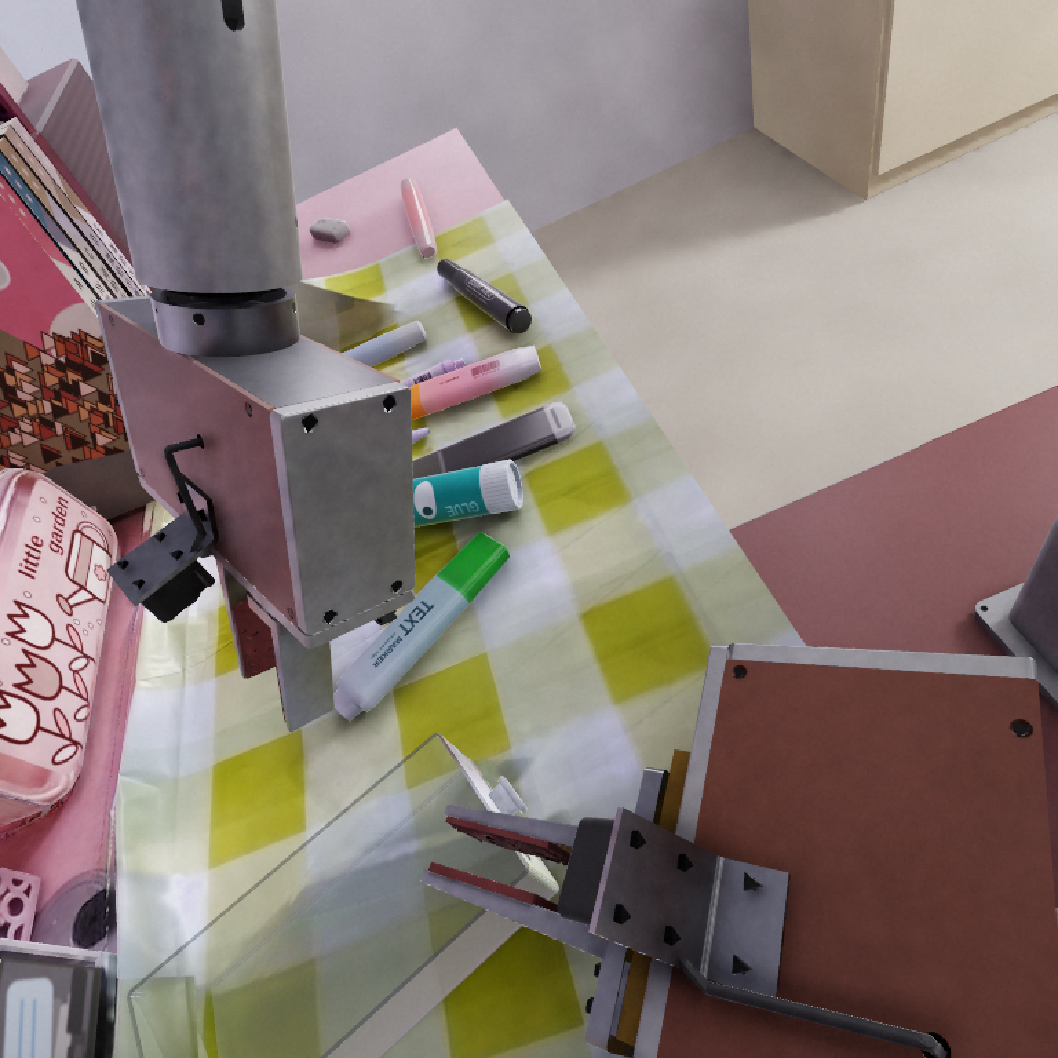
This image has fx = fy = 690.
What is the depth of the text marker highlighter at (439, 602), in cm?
35.8
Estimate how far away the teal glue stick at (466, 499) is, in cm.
40.2
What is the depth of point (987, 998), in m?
0.138
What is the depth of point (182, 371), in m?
0.226
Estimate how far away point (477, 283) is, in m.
0.530
